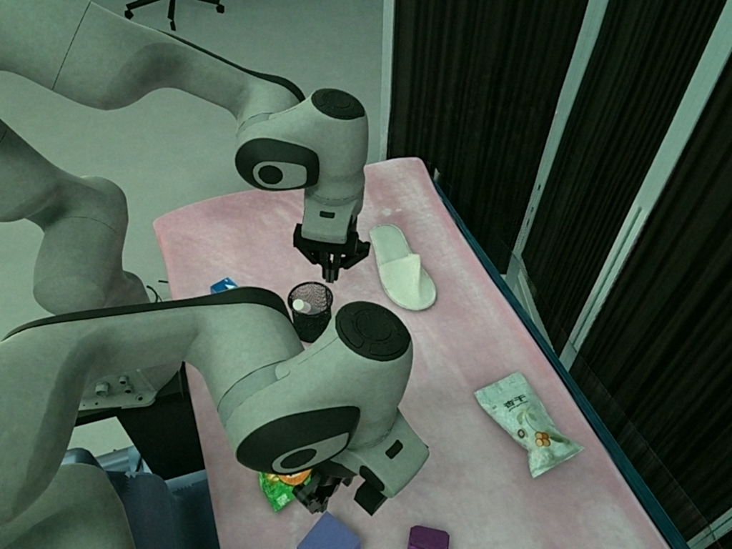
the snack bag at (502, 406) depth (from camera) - 107.0 centimeters
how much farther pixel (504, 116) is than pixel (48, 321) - 122.5 centimeters
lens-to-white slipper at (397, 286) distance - 127.9 centimeters
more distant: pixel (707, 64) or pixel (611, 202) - pixel (611, 202)
